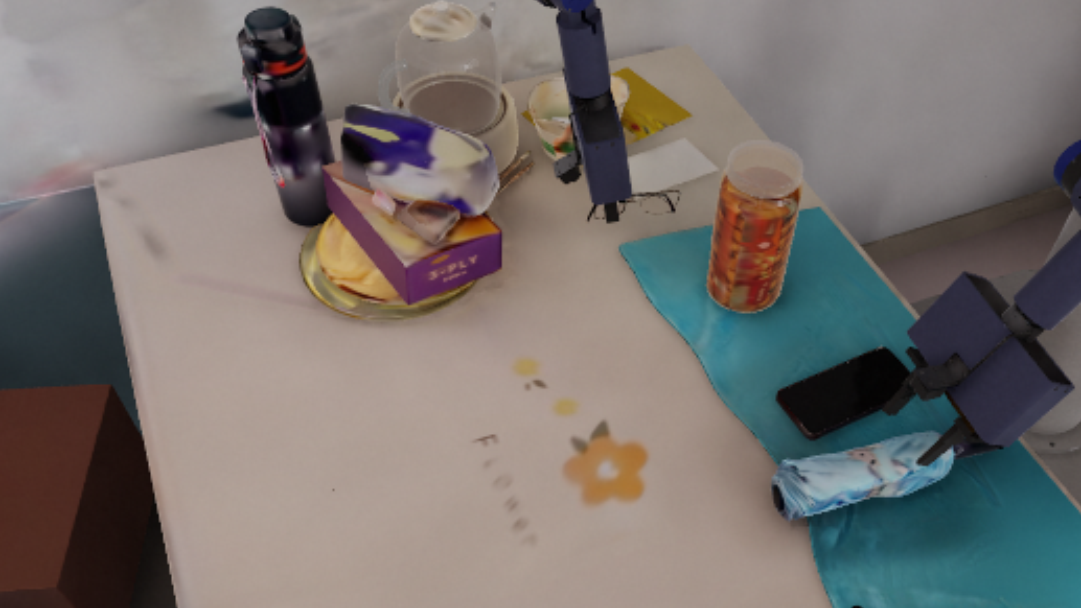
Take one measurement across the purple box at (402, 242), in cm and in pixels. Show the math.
True span ≈ 21.7 cm
Opposite edges: (338, 220), (491, 273)
Span in the image = √((491 − 338)² + (273 − 220)²) = 162 px
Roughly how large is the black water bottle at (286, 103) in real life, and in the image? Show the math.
True span ≈ 28.4 cm
Opposite edges: (258, 8), (322, 223)
Span in the image = √((322 − 258)² + (223 − 8)²) = 224 px
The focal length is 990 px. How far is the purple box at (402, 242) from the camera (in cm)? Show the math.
Depth = focal length × true span ÷ span in the image = 990 × 21.7 ÷ 162 = 132.6 cm
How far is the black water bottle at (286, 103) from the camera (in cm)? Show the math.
Depth = focal length × true span ÷ span in the image = 990 × 28.4 ÷ 224 = 125.5 cm
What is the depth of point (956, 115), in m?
2.165
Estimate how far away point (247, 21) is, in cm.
114.0
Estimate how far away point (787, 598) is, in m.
1.034
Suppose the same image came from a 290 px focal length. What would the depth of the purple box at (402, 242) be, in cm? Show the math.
Depth = focal length × true span ÷ span in the image = 290 × 21.7 ÷ 162 = 38.8 cm
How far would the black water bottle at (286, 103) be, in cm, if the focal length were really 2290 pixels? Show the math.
Depth = focal length × true span ÷ span in the image = 2290 × 28.4 ÷ 224 = 290.3 cm
